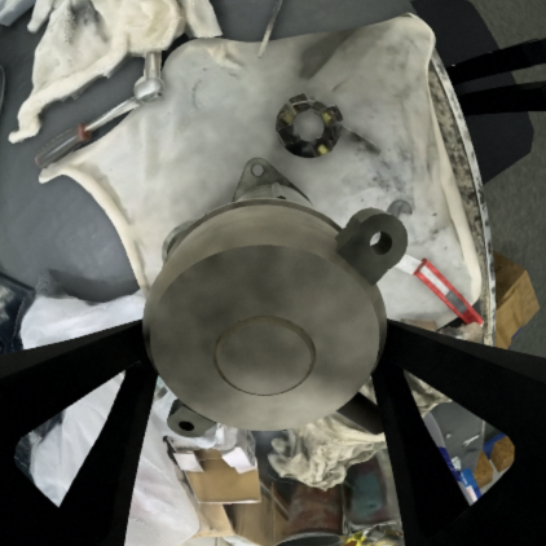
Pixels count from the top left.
the red utility knife at (465, 313)/the grey metal end cap at (255, 277) farther from lens ... the red utility knife
the small open cardboard box at (225, 481)/the dark brush holder at (318, 105) farther from lens ... the small open cardboard box
the surface at (142, 519)/the surface at (479, 120) farther from lens ... the surface at (479, 120)
the surface at (291, 409)/the surface at (285, 443) farther from lens ... the surface at (285, 443)
